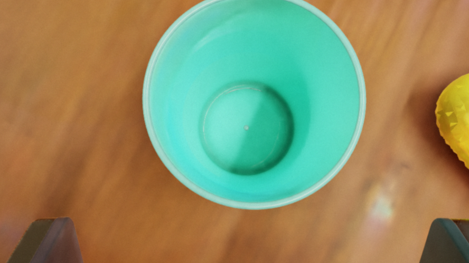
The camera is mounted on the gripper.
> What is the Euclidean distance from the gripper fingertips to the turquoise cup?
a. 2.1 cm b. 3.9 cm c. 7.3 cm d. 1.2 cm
c
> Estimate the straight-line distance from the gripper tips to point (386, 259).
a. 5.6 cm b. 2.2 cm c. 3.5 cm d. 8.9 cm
d
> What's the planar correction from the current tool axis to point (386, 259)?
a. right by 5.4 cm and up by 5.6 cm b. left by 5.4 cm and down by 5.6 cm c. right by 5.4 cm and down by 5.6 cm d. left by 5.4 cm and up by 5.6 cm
c
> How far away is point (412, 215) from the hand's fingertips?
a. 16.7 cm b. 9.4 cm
b
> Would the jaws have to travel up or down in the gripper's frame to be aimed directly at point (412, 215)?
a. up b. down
b
